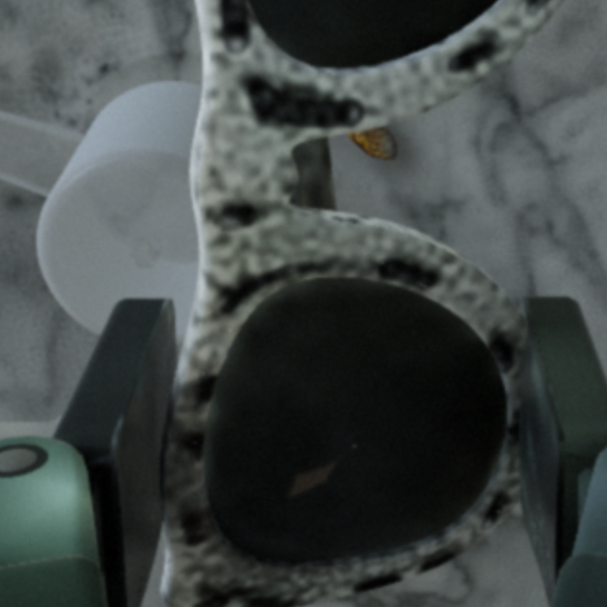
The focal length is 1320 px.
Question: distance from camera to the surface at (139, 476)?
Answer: 13.4 cm

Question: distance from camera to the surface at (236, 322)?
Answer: 13.4 cm

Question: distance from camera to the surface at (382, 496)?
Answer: 15.2 cm

